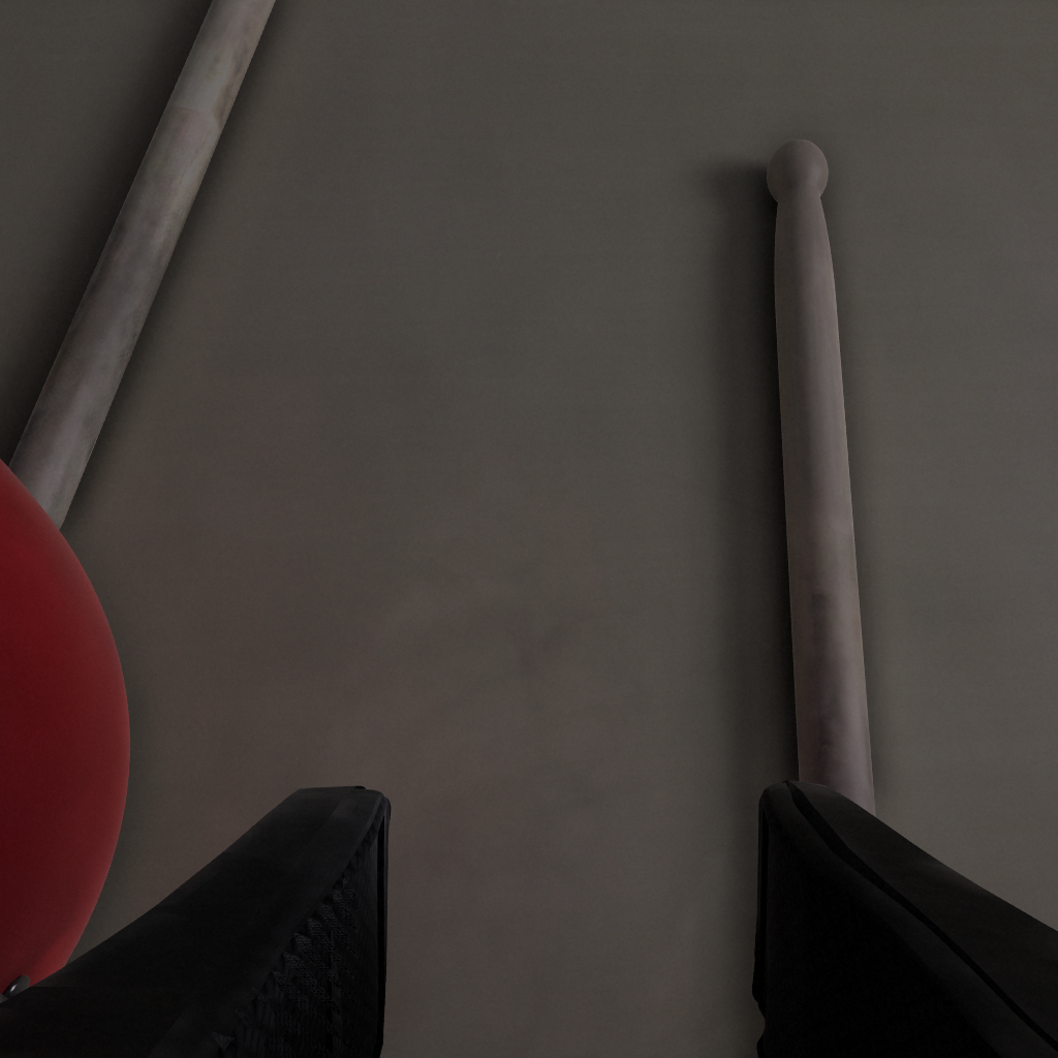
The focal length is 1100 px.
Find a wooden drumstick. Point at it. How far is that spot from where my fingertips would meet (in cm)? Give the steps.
Where the fingertips would meet: pixel (570, 901), depth ≈ 9.8 cm
Wooden drumstick: pixel (837, 653), depth ≈ 22.6 cm
Forward = object depth − fingertip depth = 22.6 − 9.8 = 12.8 cm
Right of the fingertips ≈ 6.0 cm
Down from the fingertips ≈ -0.8 cm
Straight-line distance = √(forward² + right² + down²) = √(12.8² + 6.0² + (-0.8)²) = 14.2 cm
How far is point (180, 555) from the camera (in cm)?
23.9
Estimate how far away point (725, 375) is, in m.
0.27
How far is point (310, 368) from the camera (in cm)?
26.0
